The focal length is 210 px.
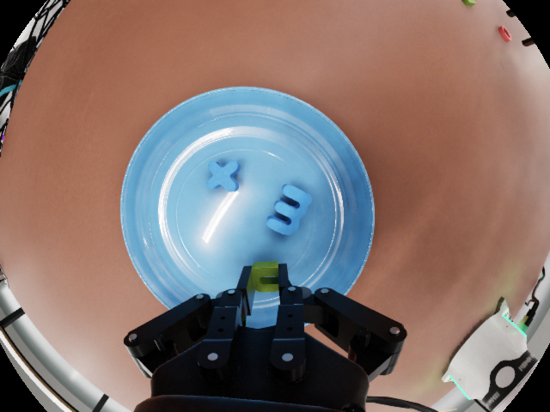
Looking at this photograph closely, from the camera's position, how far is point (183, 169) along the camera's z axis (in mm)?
163

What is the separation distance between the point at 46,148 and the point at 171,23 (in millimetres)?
233

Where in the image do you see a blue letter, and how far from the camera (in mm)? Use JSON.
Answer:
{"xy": [297, 194], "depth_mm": 152}

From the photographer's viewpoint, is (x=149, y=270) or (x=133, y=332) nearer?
(x=133, y=332)

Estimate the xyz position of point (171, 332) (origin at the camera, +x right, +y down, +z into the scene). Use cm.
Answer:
(-5.2, 6.4, 8.4)

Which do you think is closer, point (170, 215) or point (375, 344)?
point (375, 344)

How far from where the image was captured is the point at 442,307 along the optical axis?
193 millimetres

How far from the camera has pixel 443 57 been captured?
14.4 centimetres

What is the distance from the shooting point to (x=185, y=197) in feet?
0.542

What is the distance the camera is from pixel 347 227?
16.4cm

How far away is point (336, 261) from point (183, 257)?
0.135 meters

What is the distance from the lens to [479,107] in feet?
0.497

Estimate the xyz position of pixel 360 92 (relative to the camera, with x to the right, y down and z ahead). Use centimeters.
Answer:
(7.4, -9.9, 15.5)

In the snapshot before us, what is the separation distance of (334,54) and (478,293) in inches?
14.52

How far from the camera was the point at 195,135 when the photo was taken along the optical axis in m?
0.156

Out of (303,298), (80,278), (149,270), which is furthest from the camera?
(80,278)

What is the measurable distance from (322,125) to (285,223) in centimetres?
7.6

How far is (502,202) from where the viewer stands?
0.171 m
